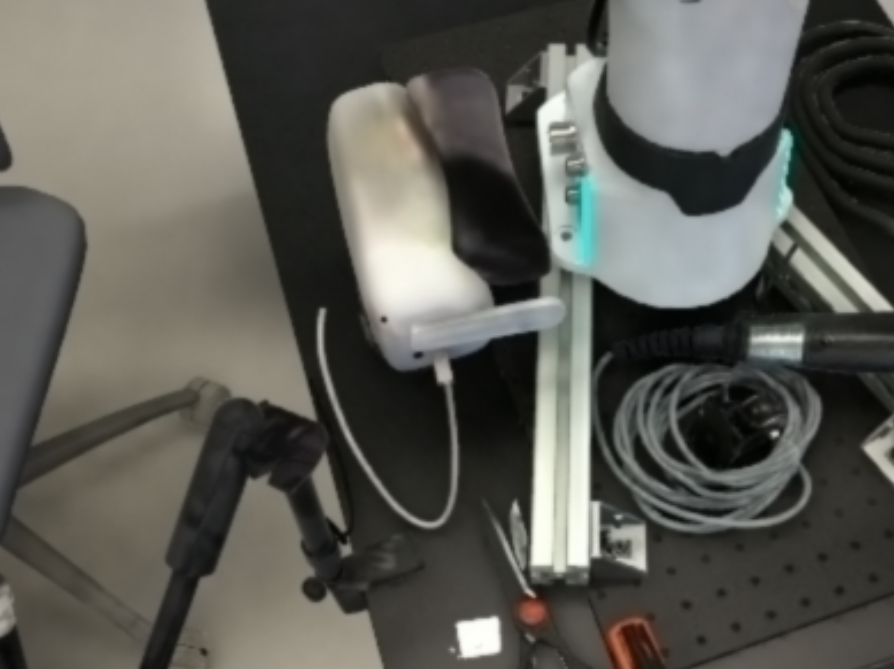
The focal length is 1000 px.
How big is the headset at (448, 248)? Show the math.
Actual size ≈ 18.1 cm
Edges: (403, 87), (477, 349)
Apparent size = √((477 − 403)² + (349 − 87)²) = 272 px
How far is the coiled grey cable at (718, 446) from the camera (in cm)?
69.2
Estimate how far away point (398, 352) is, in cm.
62.3
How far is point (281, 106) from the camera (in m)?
0.873
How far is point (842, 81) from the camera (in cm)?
89.3
